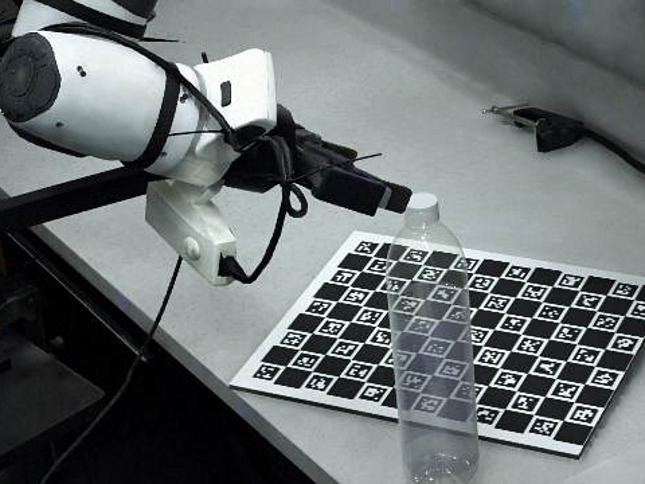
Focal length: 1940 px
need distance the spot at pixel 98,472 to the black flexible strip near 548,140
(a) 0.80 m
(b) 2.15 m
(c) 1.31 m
c

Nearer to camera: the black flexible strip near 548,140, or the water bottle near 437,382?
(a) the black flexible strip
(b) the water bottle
b

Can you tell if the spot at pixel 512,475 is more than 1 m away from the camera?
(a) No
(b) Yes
b

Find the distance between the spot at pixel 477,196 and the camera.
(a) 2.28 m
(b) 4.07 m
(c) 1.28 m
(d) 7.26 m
a

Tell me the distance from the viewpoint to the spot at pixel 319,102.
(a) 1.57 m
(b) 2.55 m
b

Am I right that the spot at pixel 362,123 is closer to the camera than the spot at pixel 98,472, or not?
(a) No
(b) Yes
b

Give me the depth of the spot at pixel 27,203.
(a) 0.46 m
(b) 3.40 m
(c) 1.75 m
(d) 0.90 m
c

